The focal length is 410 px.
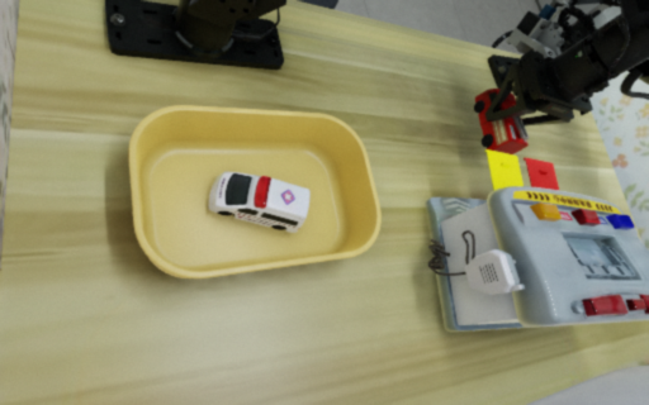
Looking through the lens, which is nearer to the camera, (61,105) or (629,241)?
(61,105)

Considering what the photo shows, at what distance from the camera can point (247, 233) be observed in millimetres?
434

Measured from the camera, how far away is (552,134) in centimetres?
76.7

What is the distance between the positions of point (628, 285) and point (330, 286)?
324mm

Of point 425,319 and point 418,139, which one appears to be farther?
point 418,139

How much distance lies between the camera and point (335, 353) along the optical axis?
436 millimetres

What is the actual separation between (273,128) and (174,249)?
164 mm

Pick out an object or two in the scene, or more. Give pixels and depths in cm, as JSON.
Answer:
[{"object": "red toy fire truck", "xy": [510, 141], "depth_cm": 55.0}, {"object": "handset cable", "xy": [437, 256], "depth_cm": 49.2}, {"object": "white toy radio handset", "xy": [486, 271], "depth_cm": 42.0}, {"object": "white toy ambulance", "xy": [256, 196], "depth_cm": 40.3}, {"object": "yellow storage tray", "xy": [176, 136], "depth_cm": 41.7}]

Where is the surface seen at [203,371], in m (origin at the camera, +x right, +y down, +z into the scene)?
(-0.110, 0.154, 0.374)

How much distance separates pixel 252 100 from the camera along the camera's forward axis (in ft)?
1.629

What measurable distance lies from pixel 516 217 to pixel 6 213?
0.482 m

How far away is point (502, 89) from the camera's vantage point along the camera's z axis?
1.803ft

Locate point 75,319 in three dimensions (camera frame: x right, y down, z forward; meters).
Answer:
(-0.209, 0.098, 0.344)

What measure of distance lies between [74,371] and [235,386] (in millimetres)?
134

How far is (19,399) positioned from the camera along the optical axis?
312mm

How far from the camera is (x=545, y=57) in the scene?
50.6cm

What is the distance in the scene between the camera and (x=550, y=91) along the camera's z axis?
0.489 meters

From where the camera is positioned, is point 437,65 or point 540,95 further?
point 437,65
